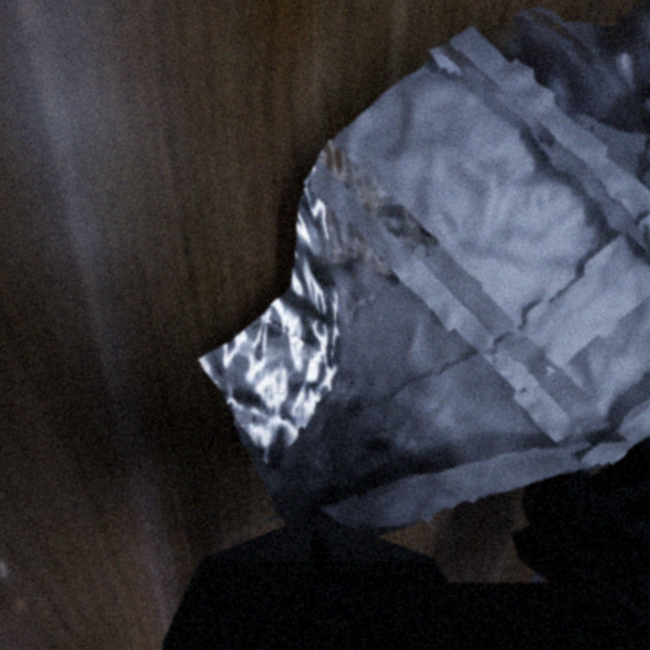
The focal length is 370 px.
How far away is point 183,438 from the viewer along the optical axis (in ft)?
0.504

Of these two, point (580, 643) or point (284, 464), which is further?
point (284, 464)

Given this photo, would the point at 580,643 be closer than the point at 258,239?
Yes

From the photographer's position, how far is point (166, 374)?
139 mm

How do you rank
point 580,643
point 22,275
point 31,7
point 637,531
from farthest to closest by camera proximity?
point 637,531 → point 22,275 → point 31,7 → point 580,643

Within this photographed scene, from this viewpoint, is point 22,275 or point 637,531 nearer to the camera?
point 22,275

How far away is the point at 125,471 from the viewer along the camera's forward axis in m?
0.148

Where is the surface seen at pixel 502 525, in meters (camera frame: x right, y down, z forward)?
(0.151, 0.172, 0.331)

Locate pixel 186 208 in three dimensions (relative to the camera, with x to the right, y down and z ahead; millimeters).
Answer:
(-45, -38, 119)

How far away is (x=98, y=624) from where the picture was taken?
6.80 inches

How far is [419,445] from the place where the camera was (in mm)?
125

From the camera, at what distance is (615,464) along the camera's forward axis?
0.198m

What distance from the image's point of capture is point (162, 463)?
154 millimetres

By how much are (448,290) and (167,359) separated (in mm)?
101

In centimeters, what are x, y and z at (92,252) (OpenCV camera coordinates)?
(-7.2, -2.3, 11.2)

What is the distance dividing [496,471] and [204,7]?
0.163m

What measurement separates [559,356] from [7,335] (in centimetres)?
15.6

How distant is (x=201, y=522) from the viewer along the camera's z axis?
17.6cm

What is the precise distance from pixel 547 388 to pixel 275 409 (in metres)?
0.080

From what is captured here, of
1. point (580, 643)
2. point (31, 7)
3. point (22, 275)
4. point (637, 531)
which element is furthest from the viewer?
point (637, 531)

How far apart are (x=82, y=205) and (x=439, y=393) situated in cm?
11.9

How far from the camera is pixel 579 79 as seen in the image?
107mm

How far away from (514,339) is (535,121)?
0.171 ft
